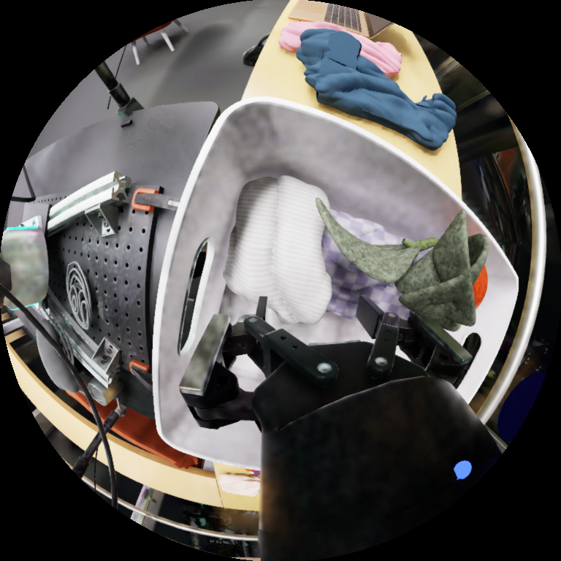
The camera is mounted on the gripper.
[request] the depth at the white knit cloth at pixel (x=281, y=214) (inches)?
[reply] Approx. 6.5 inches
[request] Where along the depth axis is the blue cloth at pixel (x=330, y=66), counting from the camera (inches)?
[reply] Approx. 6.0 inches
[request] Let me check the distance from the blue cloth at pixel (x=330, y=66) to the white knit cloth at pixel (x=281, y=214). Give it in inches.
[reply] Approx. 10.6 inches
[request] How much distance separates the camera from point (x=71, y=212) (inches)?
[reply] Approx. 6.2 inches
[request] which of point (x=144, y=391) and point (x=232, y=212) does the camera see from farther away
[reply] Point (x=144, y=391)
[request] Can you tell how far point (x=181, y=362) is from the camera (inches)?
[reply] Approx. 5.8 inches
